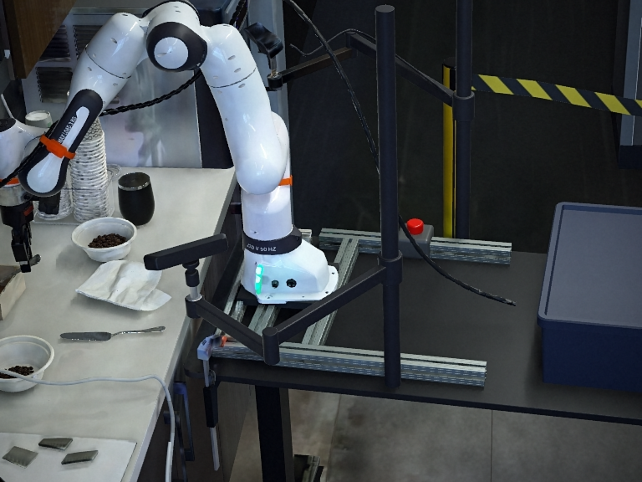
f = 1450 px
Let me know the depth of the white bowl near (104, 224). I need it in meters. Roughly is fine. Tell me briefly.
Around 3.5 metres.
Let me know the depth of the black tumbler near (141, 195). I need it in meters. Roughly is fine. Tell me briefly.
Around 3.5 metres.
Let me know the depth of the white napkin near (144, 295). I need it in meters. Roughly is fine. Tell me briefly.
Around 3.3 metres.
